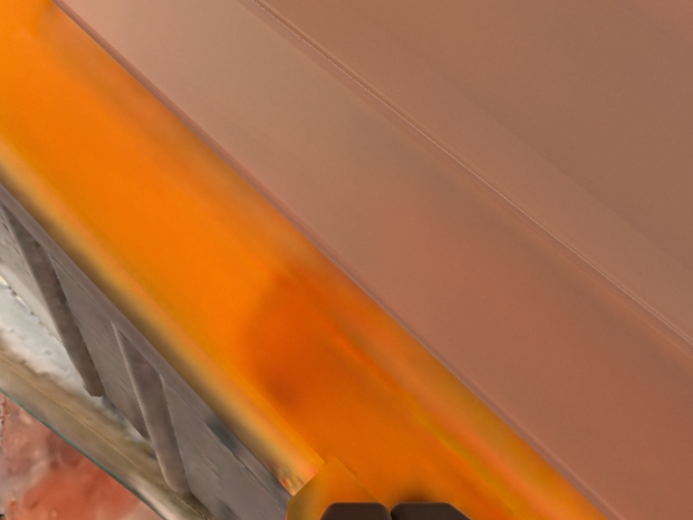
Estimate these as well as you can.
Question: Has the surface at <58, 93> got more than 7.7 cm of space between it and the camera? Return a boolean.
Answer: true

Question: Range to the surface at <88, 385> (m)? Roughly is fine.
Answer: about 0.25 m

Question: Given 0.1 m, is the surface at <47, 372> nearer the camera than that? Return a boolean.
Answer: false

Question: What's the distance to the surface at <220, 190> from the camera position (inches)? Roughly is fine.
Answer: about 4 in

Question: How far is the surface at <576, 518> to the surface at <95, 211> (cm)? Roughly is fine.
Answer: about 6 cm

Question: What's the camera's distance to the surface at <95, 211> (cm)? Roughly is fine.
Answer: about 10 cm

